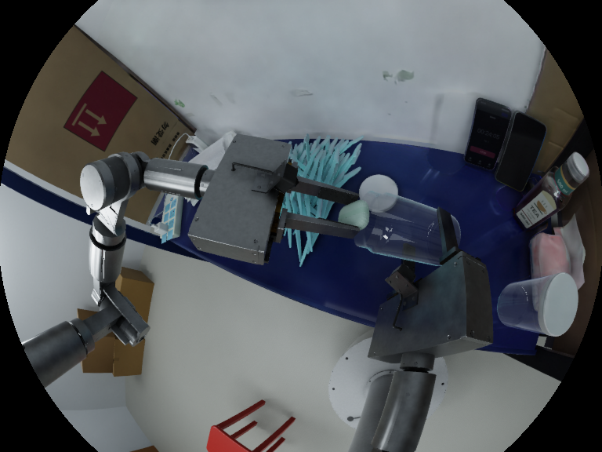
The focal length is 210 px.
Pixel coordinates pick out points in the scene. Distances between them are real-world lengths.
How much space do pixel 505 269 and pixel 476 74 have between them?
351mm

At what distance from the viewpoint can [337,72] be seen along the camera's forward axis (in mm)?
326

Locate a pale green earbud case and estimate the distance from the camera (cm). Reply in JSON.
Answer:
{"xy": [361, 220], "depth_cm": 24.8}

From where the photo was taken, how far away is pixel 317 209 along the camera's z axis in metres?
0.43

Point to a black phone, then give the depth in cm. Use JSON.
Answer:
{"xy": [516, 164], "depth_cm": 24.3}

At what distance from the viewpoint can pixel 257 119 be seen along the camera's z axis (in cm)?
55.8

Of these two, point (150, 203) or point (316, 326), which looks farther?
point (316, 326)

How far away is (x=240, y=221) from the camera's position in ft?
0.69

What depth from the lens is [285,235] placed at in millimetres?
467

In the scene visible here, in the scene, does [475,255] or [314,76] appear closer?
[475,255]

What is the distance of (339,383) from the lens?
697mm

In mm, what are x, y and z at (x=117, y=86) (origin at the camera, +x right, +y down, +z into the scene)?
(-555, -420, 352)

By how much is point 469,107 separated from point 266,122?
20.82 inches

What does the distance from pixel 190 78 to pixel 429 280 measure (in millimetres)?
678

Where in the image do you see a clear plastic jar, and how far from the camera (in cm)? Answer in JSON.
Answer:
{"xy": [516, 306], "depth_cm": 17.6}

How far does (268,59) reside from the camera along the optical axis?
0.33 metres

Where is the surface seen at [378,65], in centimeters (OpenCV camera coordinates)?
(13.7, -28.5, 27.7)

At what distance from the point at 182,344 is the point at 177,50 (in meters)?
1.99

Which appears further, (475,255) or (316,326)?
(316,326)

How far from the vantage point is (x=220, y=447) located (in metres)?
0.57
